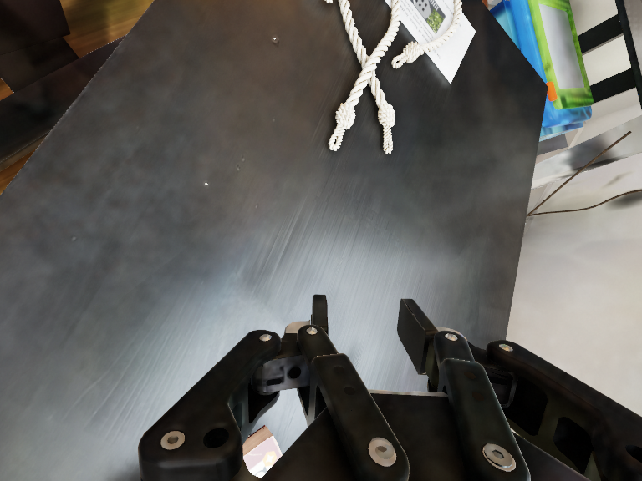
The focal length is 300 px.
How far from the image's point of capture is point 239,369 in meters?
0.093

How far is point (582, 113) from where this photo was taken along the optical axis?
740 mm

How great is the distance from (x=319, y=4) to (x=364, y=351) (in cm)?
37.7

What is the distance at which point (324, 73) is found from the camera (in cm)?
31.9

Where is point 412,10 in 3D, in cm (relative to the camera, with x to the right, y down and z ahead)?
(12.1, -30.6, 40.0)

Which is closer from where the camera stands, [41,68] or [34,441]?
[34,441]

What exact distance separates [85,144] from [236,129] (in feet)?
0.371

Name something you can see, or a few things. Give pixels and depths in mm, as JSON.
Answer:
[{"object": "cream rope", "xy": [412, 54], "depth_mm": 371}]

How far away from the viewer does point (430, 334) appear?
129 mm

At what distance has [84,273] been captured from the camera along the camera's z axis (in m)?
0.197

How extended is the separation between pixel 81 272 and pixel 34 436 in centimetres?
10.3

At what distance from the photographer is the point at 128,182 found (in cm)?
21.6

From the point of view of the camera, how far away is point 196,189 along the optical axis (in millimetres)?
240

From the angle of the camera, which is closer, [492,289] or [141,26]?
[141,26]

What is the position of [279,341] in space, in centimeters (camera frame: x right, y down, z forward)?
(-1.6, 3.8, 11.2)

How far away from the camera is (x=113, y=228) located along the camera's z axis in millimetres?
208

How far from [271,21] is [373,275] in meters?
0.279

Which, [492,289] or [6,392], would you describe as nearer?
[6,392]
